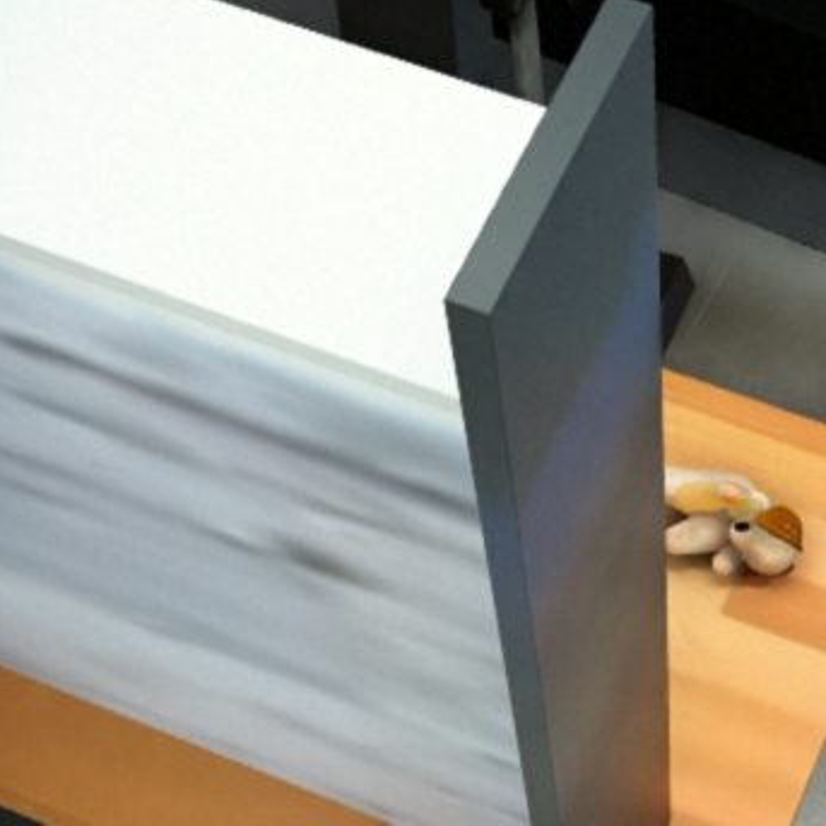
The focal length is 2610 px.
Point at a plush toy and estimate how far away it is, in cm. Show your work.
Pixel: (769, 543)
Edges: (683, 520), (801, 528)
Apparent span = √((801 - 683)² + (528 - 520)²) = 118 px
Actual span ≈ 5.1 cm
Distance = focal length · actual span / apparent span = 2610 · 5.1 / 118 = 112.8 cm
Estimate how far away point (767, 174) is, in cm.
193.8
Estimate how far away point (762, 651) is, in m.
1.109
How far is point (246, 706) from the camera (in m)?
1.024
